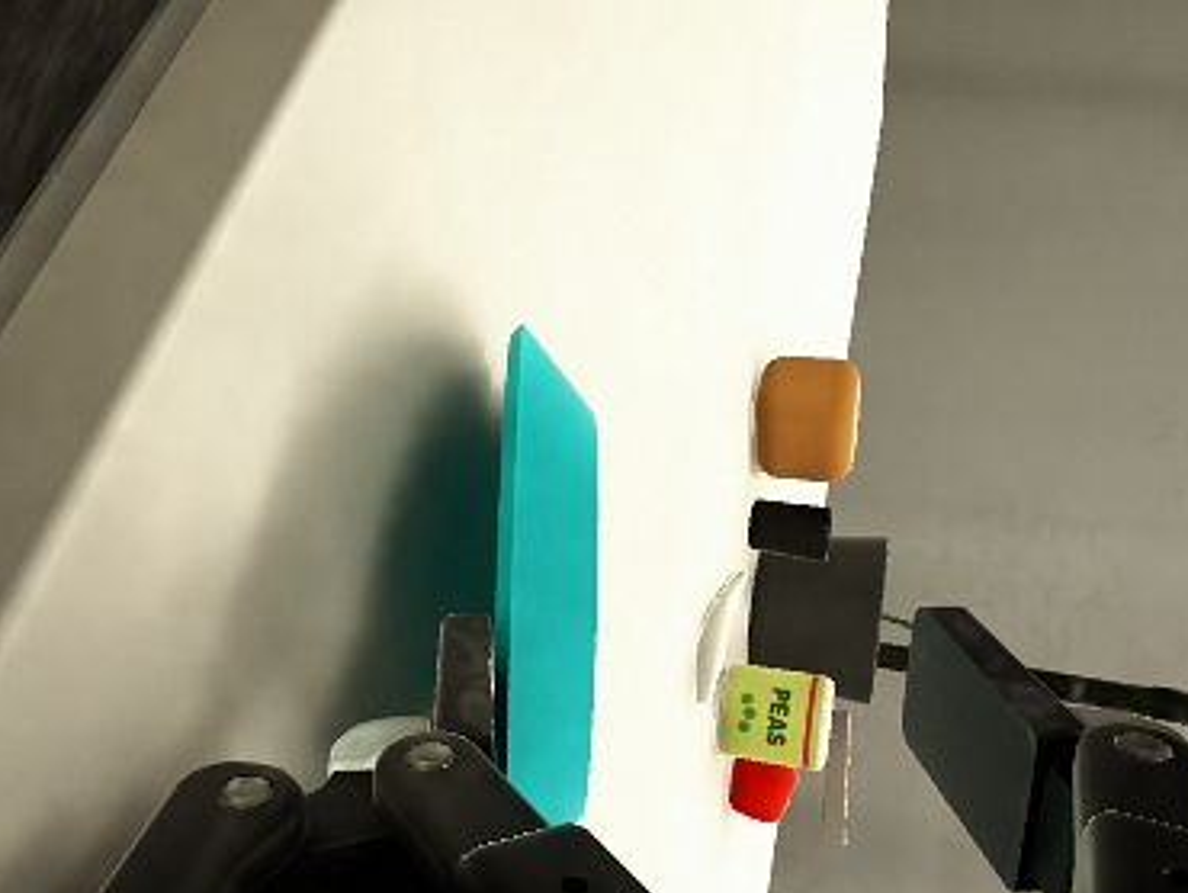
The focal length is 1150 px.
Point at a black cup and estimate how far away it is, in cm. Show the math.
Position in the image: (775, 528)
Edge pixels: (748, 524), (830, 535)
Apparent size = √((830 − 748)² + (535 − 524)²) = 83 px
True size ≈ 4.1 cm
Distance from the camera = focal length × true size ÷ apparent size = 1150 × 4.1 ÷ 83 = 56.8 cm
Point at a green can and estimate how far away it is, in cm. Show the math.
Position in the image: (775, 698)
Edge pixels: (719, 709), (830, 724)
Apparent size = √((830 − 719)² + (724 − 709)²) = 112 px
True size ≈ 5.2 cm
Distance from the camera = focal length × true size ÷ apparent size = 1150 × 5.2 ÷ 112 = 53.4 cm
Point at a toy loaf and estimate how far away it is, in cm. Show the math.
Position in the image: (801, 390)
Edge pixels: (807, 357), (807, 481)
Apparent size = 481 − 357 = 124 px
True size ≈ 6.3 cm
Distance from the camera = focal length × true size ÷ apparent size = 1150 × 6.3 ÷ 124 = 58.4 cm
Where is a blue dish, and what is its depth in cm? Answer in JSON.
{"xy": [547, 756], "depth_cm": 15.7}
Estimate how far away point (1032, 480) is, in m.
1.831
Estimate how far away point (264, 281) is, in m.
0.142
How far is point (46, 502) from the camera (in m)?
0.113
